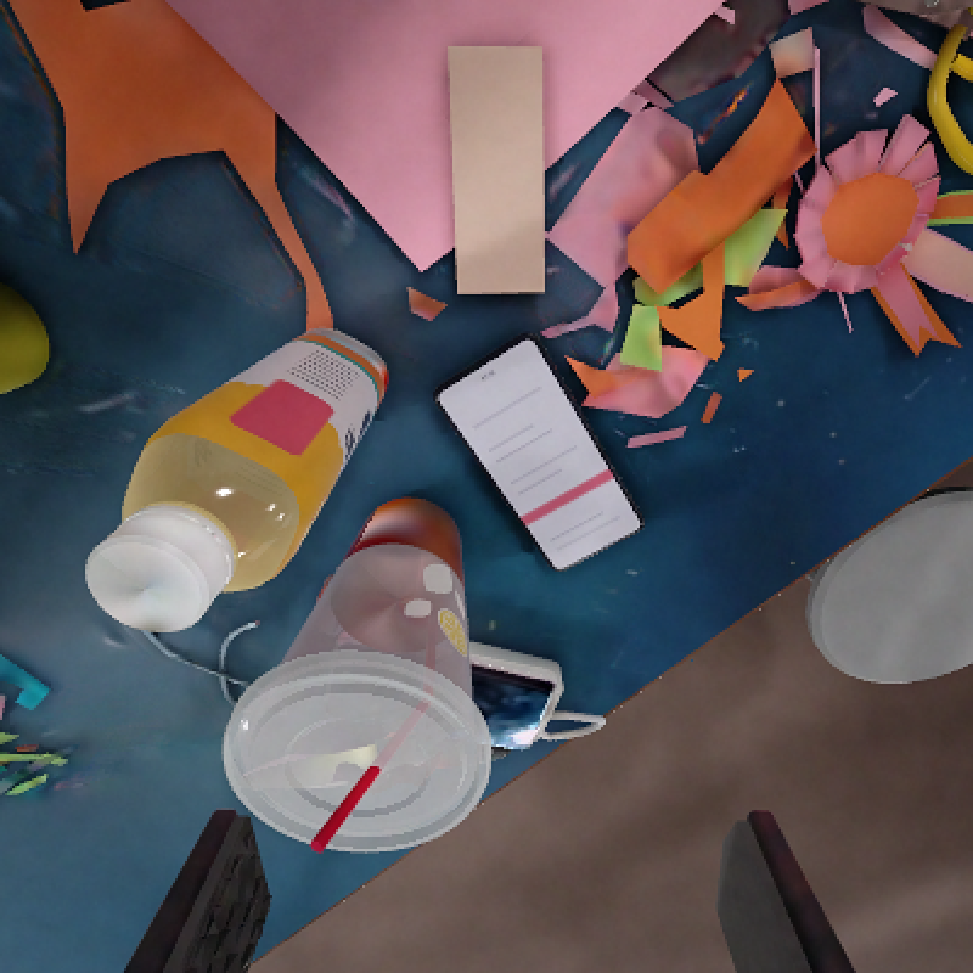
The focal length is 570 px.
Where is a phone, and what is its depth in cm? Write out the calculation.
Position in the image: (585, 519)
Endpoints: (493, 483), (590, 425)
Size in pixels = √((590 - 493)² + (483 - 425)²) = 113 px
Physical size ≈ 7.3 cm
Depth = focal length · physical size / size in pixels = 570 · 7.3 / 113 = 36.8 cm
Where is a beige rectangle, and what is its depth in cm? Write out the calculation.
Position in the image: (485, 98)
Endpoints: (452, 170), (544, 168)
Size in pixels = √((544 - 452)² + (170 - 168)²) = 92 px
Physical size ≈ 4.8 cm
Depth = focal length · physical size / size in pixels = 570 · 4.8 / 92 = 29.7 cm
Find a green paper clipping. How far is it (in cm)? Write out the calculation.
Position in the image: (640, 339)
Endpoints: (640, 366), (652, 306)
Size in pixels = √((652 - 640)² + (366 - 306)²) = 61 px
Physical size ≈ 3.5 cm
Depth = focal length · physical size / size in pixels = 570 · 3.5 / 61 = 32.7 cm
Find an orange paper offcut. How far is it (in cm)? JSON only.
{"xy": [125, 54], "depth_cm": 27.4}
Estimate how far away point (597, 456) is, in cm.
36.3
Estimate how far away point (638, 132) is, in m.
0.294
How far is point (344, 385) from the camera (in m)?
0.265
